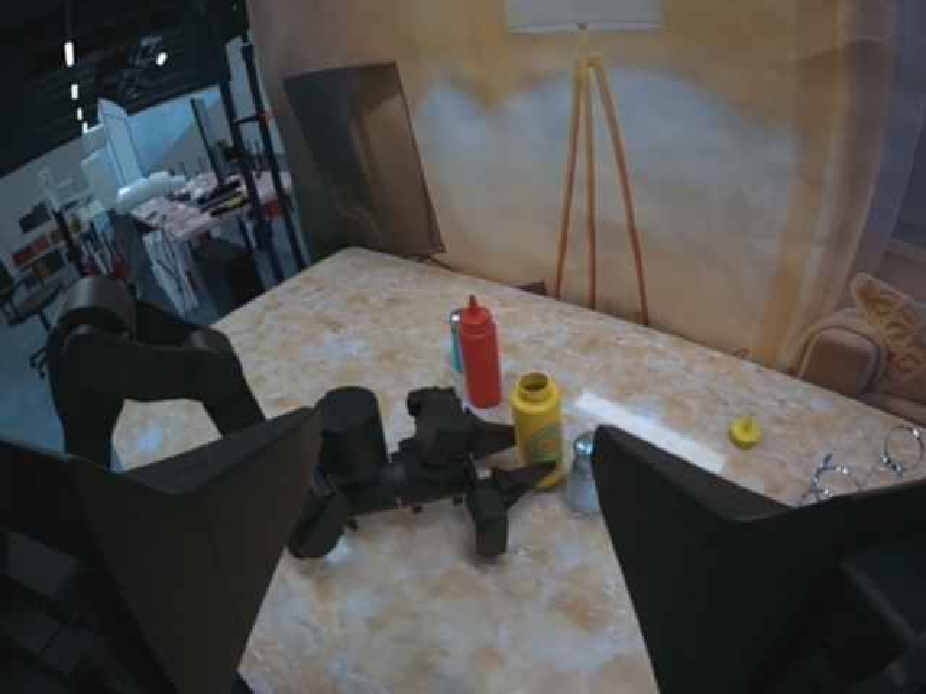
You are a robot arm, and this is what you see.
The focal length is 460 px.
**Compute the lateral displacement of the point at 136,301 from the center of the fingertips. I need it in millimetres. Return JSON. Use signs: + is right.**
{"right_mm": -221}

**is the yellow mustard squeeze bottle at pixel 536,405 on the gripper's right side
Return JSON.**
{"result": true}

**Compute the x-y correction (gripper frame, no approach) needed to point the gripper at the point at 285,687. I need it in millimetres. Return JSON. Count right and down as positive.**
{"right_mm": -157, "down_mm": 334}

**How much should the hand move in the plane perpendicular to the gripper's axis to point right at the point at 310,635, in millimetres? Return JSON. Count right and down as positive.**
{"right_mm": -141, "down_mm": 314}

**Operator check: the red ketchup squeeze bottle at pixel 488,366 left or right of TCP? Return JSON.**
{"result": "right"}

